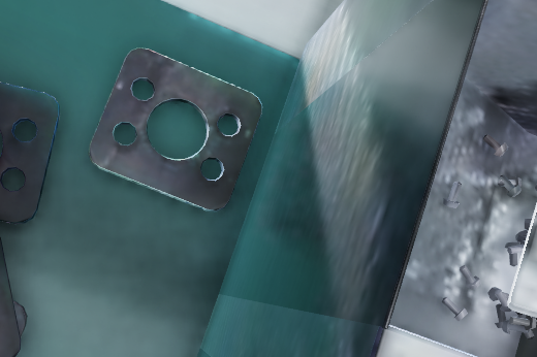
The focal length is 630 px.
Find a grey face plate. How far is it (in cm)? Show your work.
Position in the image: (235, 100)
Opposite edges: (106, 102), (245, 157)
Span in pixels = sqrt((245 - 106)^2 + (157 - 102)^2) = 149 px
Real span ≈ 5.9 cm
Depth = focal length * real span / span in pixels = 630 * 5.9 / 149 = 24.9 cm
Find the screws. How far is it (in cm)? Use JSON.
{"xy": [503, 297], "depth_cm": 16.3}
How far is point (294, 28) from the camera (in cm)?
26.3
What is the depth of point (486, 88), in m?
0.157
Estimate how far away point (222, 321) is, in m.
0.221
